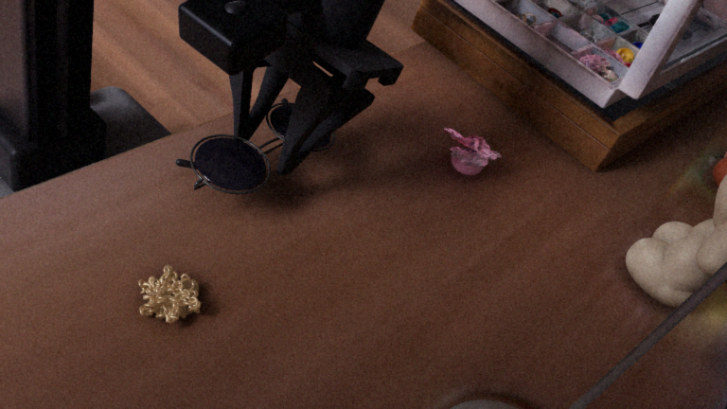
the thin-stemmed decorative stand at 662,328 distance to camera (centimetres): 29.0
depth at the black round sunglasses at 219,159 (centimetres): 44.9
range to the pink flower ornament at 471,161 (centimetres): 54.9
